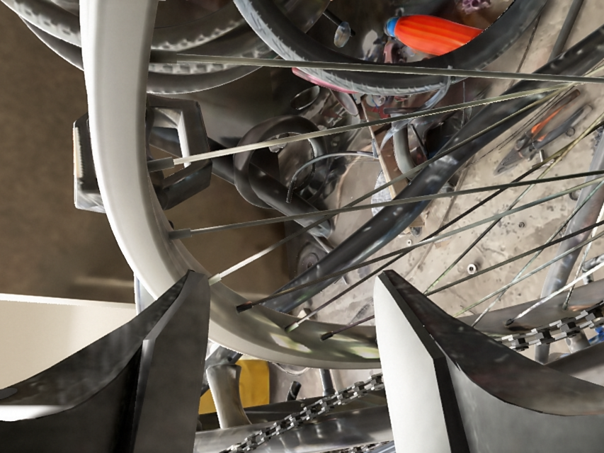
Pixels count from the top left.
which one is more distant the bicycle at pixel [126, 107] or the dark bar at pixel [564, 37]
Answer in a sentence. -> Measured from the camera, the farther of the bicycle at pixel [126, 107] and the dark bar at pixel [564, 37] is the dark bar.
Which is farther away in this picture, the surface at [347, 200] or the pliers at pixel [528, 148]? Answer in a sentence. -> Between the surface at [347, 200] and the pliers at pixel [528, 148], the greater distance from the camera belongs to the surface at [347, 200].
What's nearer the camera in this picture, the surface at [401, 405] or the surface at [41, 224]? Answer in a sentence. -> Comparing the surface at [401, 405] and the surface at [41, 224], the smaller distance from the camera belongs to the surface at [401, 405].
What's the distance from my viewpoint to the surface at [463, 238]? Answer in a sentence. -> From the viewpoint of this photo, the surface at [463, 238] is 44in away.
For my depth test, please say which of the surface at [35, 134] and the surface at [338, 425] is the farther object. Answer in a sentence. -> Comparing the surface at [35, 134] with the surface at [338, 425], the object at greater depth is the surface at [35, 134].
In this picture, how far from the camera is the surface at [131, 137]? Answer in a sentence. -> Seen from the camera, the surface at [131, 137] lies at a depth of 6in.
